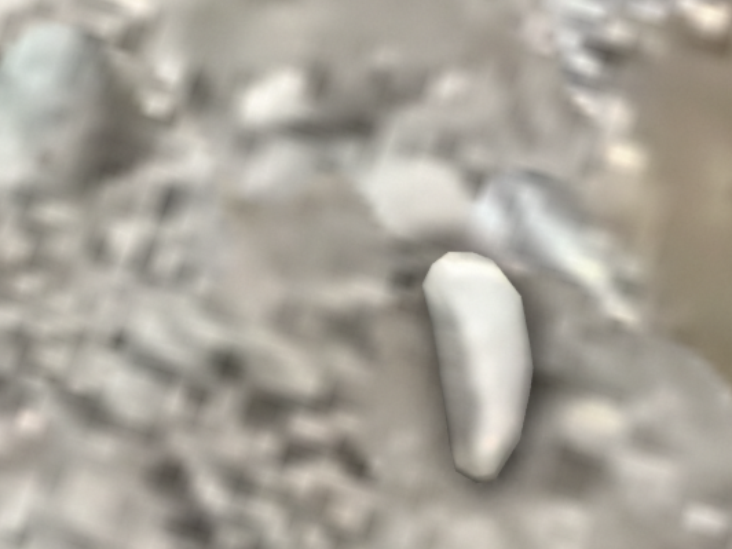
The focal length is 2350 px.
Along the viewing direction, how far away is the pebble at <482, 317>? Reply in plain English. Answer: The camera sees the pebble at <482, 317> at a depth of 15.8 in.
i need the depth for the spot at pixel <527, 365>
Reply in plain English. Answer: The spot at pixel <527, 365> sits 15.8 in from the camera.
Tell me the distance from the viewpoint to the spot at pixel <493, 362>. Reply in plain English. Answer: The spot at pixel <493, 362> sits 15.7 in from the camera.
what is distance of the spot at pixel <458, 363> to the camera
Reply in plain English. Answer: From the viewpoint of this photo, the spot at pixel <458, 363> is 15.7 in away.
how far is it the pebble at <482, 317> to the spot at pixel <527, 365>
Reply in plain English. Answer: Taking depth into account, the pebble at <482, 317> and the spot at pixel <527, 365> are 0.4 in apart.
